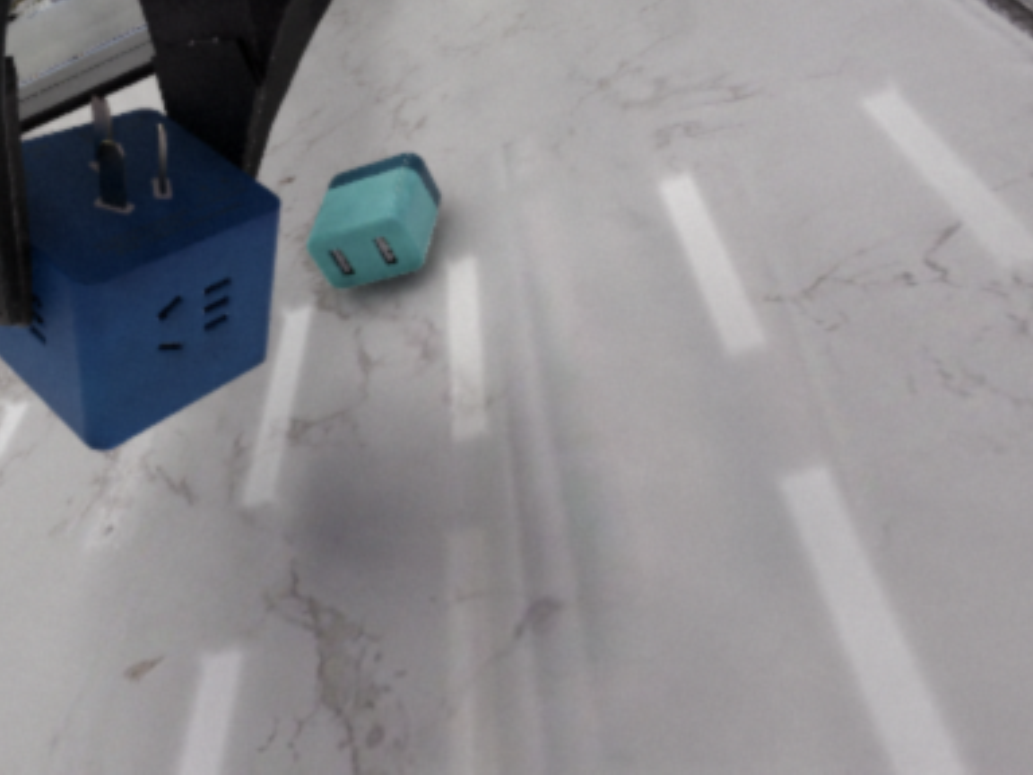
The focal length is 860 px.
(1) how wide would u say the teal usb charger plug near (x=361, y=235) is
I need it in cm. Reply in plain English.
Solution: To fit around the teal usb charger plug near (x=361, y=235), the fingers should spread 5.3 cm.
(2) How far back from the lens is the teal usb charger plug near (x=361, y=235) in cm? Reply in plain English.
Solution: In camera coordinates, the teal usb charger plug near (x=361, y=235) has a depth of 30.5 cm.
